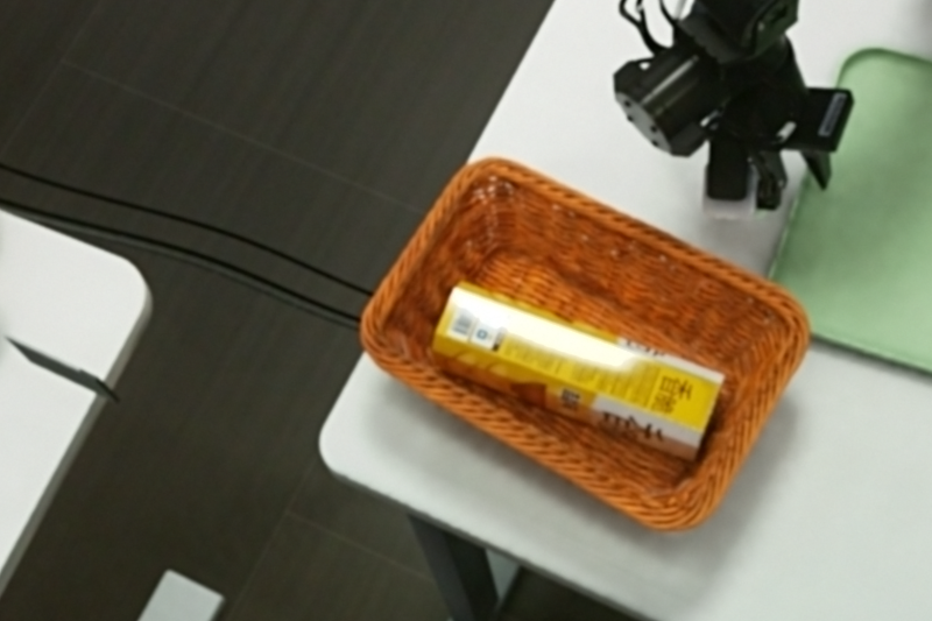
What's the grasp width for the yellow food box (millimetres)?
That'd be about 69 millimeters.
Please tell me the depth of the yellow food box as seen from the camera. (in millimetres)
Estimated at 1172 millimeters.
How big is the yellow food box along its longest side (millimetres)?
Best guess, 209 millimeters.
